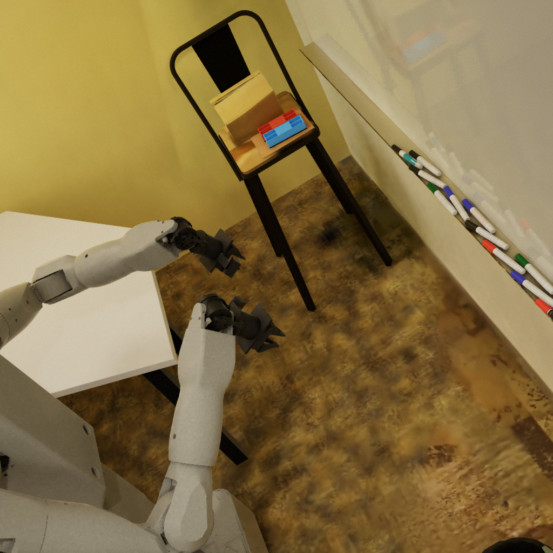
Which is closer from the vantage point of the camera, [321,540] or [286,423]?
[321,540]

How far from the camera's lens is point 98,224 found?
256.8 centimetres

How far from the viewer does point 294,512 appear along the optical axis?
94.82 inches

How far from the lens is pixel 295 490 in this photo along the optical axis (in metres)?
2.46

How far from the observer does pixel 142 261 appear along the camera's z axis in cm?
176.5

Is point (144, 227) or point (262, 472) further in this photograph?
point (262, 472)

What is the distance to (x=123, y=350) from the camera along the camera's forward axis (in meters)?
2.12

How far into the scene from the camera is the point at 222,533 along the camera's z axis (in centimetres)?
219.8

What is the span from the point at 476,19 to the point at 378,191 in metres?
1.99

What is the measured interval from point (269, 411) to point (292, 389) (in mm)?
123

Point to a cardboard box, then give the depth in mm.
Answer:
(237, 119), 2472 mm

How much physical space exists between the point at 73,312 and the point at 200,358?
1002mm

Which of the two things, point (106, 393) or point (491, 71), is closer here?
point (491, 71)

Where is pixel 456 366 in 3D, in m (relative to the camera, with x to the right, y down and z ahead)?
(0.636, 0.318, 2.505)

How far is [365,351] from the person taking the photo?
8.841 feet

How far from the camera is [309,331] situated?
285.8 cm

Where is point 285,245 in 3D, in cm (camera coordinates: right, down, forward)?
(3.6, -11.5, 266.9)

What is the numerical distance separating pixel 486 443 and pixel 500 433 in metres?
0.06

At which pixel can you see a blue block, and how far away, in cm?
(276,133), 242.5 cm

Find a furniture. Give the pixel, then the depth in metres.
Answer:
(249, 159), 2.447 metres
